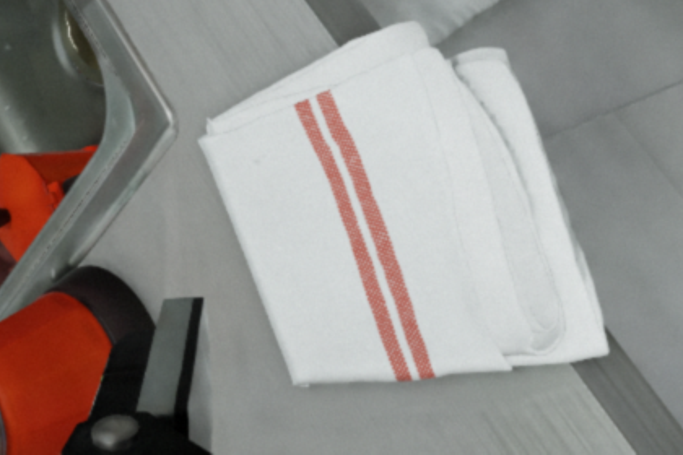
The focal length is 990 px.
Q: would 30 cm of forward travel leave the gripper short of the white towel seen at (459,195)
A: no
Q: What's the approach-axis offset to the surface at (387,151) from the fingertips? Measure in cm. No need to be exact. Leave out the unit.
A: 28
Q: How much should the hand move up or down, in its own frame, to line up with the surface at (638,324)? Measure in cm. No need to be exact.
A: down 15
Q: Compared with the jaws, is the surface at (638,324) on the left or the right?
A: right
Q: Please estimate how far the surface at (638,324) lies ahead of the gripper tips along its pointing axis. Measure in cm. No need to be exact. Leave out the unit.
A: 32
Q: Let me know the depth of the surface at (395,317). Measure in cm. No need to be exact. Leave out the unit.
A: 47
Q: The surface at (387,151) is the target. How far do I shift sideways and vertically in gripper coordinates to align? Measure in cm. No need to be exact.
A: right 3 / down 5
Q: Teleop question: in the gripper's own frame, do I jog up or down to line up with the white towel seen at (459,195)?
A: down
